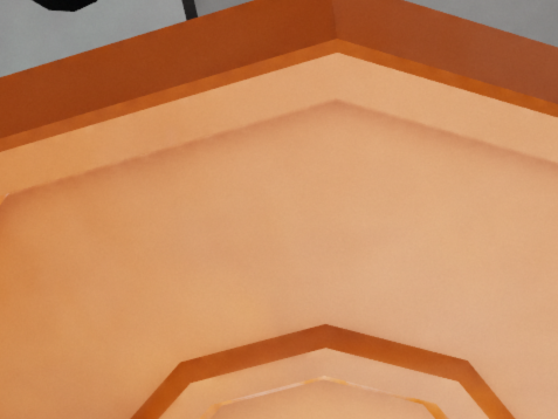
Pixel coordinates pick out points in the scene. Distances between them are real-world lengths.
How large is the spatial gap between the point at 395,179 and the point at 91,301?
0.060 ft

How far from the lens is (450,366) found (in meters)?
0.080

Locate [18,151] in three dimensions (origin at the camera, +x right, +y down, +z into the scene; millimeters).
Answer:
(-13, -3, 71)

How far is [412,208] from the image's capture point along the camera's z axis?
2.95 inches

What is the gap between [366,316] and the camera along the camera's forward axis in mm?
79

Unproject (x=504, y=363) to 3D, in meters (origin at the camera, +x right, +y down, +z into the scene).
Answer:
(0.013, 0.009, 0.081)

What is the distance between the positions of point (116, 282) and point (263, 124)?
0.042 ft

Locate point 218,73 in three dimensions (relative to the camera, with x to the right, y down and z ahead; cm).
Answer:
(-0.3, -0.7, 6.9)

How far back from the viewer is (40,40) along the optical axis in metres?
0.164

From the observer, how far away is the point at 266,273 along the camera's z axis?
7.7 cm

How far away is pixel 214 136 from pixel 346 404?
0.019m

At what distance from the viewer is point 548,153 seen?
72mm

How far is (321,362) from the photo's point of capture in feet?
0.260

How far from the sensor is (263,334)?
0.079m

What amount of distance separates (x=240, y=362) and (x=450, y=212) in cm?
1.5

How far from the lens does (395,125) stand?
72 millimetres
